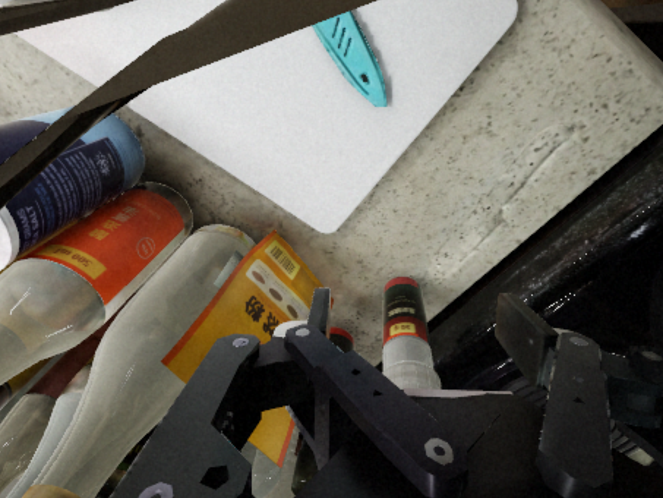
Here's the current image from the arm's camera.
what's the gap in depth from pixel (428,10) to pixel (414,308)
10.3 centimeters.
Determine the distance from pixel (193,365) to pixel (192,98).
21.1 centimeters.
please estimate depth for pixel (299,154)
30.2 centimeters.
